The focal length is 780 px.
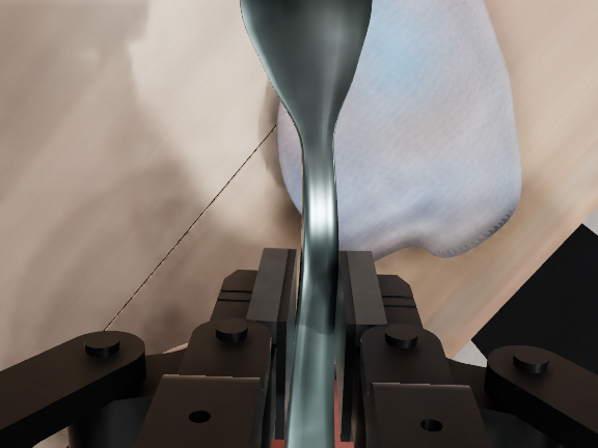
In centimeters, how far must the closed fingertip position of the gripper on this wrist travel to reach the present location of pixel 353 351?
3.1

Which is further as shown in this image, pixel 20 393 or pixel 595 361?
pixel 595 361

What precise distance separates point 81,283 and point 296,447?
0.407ft

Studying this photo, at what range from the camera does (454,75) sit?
259 millimetres

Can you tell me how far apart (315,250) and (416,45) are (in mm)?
124

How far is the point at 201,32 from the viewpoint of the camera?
246 mm

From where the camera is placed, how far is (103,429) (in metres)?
0.110

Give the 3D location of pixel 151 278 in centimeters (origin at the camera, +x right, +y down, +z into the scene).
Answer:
(-5.4, 2.0, 28.4)

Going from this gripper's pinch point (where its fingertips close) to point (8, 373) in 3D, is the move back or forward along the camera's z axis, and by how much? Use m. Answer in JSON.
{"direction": "back", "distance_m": 0.051}

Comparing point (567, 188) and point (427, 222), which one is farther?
point (567, 188)

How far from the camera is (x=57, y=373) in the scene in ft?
0.346

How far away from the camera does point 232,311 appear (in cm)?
13.7

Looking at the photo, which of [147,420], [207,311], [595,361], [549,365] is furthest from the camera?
[595,361]

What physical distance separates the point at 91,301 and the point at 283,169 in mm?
86

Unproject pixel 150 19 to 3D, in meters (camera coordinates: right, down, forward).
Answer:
(-0.046, -0.063, 0.239)

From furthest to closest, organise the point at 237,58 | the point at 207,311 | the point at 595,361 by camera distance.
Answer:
the point at 595,361 > the point at 207,311 > the point at 237,58

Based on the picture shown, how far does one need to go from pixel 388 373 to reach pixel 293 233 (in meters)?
0.188

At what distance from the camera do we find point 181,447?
0.082 meters

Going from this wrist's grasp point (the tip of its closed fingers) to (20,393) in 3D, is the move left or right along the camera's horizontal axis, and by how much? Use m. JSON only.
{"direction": "left", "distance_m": 0.039}

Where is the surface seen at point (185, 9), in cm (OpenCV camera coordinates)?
(-3.5, -6.6, 24.1)

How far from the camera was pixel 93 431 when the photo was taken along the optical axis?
110 millimetres

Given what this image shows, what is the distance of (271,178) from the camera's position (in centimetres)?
28.0

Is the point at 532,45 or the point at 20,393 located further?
the point at 532,45

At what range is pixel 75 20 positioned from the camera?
232 mm

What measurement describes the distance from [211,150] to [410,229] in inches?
3.07

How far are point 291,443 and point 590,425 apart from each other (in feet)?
0.320

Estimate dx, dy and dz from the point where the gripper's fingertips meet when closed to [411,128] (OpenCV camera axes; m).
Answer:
(0.035, -0.049, 0.106)
